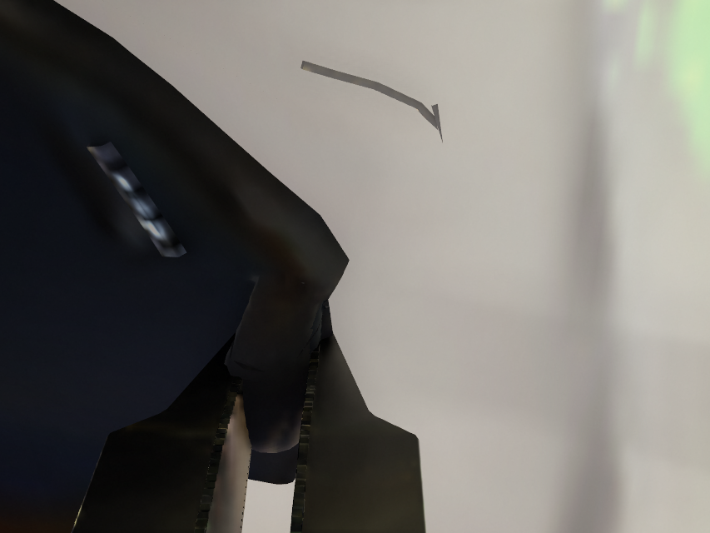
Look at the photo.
[request] How far is the spot at (161, 127) from the spot at (191, 447) in cm? Number only.
[reply] 3.6
[request] What's the distance from my viewpoint to the spot at (161, 127) in cm? Number only.
[reply] 10.4
[request] Measure the spot at (125, 501) to the spot at (43, 104), straight line. [cm] Number only.
[reply] 4.7
[request] The spot at (180, 103): less than 21 cm from camera? Yes or no?
[reply] Yes.
[request] Along the viewing direction, how far away is the spot at (191, 447) in cm? Number only.
[reply] 10.0
[request] What's the depth to the spot at (125, 501) in cm? Number only.
[reply] 9.3
[request] Which object has the greater depth, the spot at (37, 337) or the spot at (71, 104)?
[reply] spot at (37, 337)
